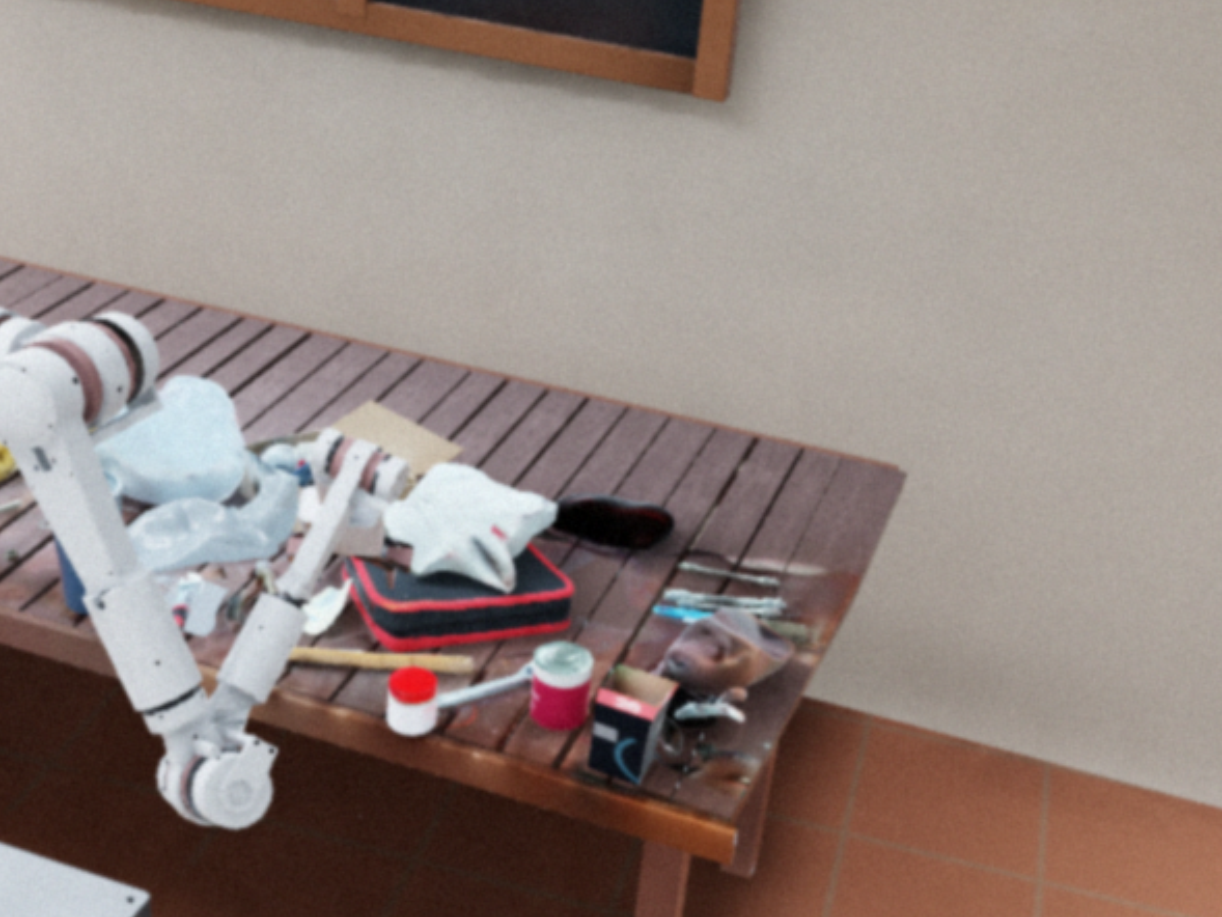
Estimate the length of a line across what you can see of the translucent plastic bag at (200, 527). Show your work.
True size ≈ 8.9 cm
Edges: (197, 498), (205, 561)
Apparent size = √((205 - 197)² + (561 - 498)²) = 64 px
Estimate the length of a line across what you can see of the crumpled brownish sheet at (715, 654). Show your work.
True size ≈ 10.6 cm
Edges: (684, 629), (752, 683)
Apparent size = √((752 - 684)² + (683 - 629)²) = 87 px
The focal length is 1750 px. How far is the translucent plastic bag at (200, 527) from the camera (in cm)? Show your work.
Distance = focal length × true size / apparent size = 1750 × 8.9 / 64 = 243.4 cm
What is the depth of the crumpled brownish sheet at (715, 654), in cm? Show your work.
Distance = focal length × true size / apparent size = 1750 × 10.6 / 87 = 213.2 cm
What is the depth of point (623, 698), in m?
1.942
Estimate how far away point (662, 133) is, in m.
2.989
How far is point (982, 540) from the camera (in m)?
3.127
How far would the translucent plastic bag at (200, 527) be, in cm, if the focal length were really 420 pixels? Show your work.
Distance = focal length × true size / apparent size = 420 × 8.9 / 64 = 58.4 cm
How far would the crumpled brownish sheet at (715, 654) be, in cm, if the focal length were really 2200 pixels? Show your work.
Distance = focal length × true size / apparent size = 2200 × 10.6 / 87 = 268.0 cm
